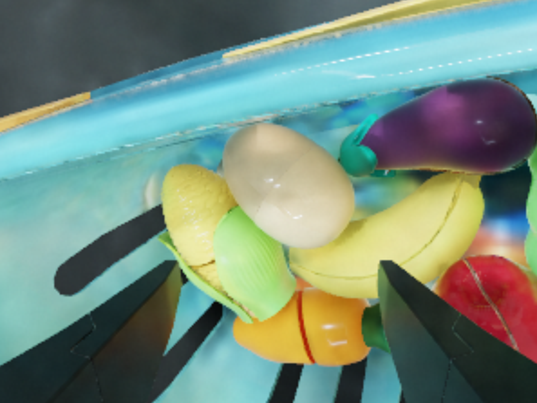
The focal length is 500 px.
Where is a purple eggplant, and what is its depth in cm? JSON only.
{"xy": [389, 143], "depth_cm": 18.4}
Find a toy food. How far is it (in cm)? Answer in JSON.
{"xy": [320, 214], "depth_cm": 18.8}
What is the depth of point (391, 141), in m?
0.18
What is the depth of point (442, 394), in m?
0.10
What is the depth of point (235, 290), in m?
0.21
